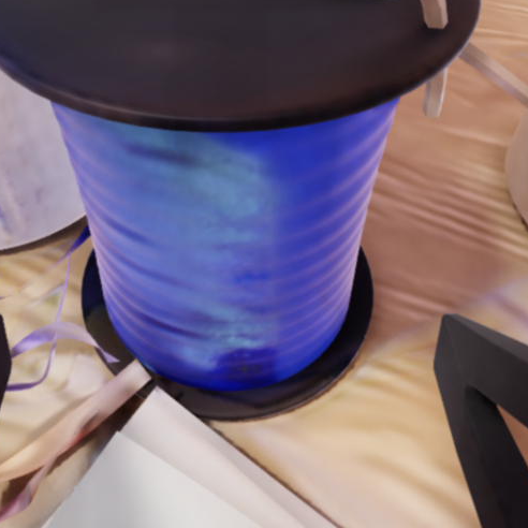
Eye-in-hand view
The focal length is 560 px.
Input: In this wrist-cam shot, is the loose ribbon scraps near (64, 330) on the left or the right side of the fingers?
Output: left
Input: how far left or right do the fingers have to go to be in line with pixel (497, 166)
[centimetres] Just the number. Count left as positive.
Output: -10.0
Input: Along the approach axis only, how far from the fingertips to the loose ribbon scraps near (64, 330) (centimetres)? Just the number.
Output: 3.3
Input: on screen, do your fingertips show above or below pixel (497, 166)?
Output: below
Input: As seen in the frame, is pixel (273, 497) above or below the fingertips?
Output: below
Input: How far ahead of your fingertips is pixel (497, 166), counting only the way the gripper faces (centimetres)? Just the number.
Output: 9.9
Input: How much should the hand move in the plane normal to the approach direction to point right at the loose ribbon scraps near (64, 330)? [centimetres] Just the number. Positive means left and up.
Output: (4.4, -2.3)
